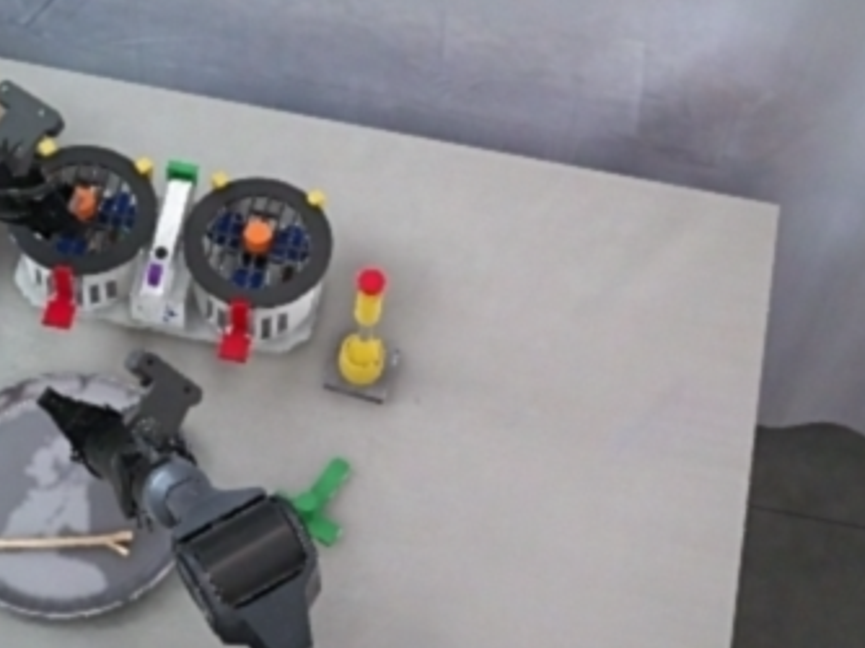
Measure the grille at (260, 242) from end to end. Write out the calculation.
Actual size: about 14.8 cm
Opposite edges: (184, 227), (331, 257)
Size in pixels = sqrt((331 - 184)^2 + (257 - 227)^2) = 150 px
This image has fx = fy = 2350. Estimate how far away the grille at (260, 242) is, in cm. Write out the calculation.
Depth = focal length * actual size / size in pixels = 2350 * 14.8 / 150 = 231.9 cm
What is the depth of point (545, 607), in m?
2.27
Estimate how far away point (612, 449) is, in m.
2.37
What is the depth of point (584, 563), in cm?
230.1
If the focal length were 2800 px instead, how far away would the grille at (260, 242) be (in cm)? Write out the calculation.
Depth = focal length * actual size / size in pixels = 2800 * 14.8 / 150 = 276.3 cm
